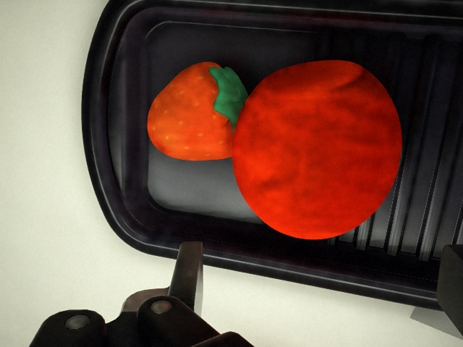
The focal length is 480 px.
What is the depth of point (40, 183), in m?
0.326
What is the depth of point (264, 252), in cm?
27.1
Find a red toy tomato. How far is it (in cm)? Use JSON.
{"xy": [303, 183], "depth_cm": 19.4}
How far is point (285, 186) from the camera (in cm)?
19.6
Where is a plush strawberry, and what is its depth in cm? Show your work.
Location: (179, 121)
Endpoints: (183, 159), (210, 62)
Size in pixels = √((210 - 183)² + (159 - 62)²) = 101 px
Physical size ≈ 5.1 cm
Depth = focal length × physical size / size in pixels = 480 × 5.1 / 101 = 24.2 cm
